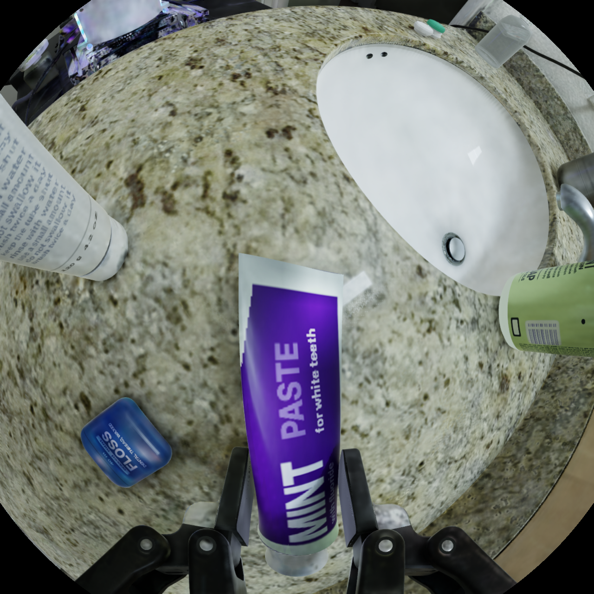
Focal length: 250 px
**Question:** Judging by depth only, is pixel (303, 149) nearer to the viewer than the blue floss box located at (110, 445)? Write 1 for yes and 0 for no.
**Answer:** 0

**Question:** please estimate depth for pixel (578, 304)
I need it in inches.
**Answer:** It's roughly 3.2 in from the lens.

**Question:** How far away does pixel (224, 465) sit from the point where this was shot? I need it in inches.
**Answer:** Its depth is about 4.7 in.

